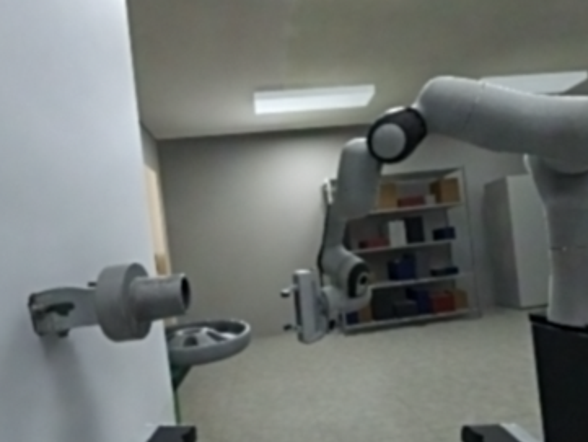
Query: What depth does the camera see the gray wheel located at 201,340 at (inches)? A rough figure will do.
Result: 29 inches
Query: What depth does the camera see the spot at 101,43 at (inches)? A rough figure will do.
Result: 20 inches
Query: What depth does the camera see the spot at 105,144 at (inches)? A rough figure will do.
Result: 18 inches
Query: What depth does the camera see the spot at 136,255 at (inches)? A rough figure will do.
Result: 19 inches
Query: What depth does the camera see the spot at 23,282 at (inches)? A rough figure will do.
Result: 10 inches
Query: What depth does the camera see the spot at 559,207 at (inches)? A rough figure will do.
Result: 24 inches
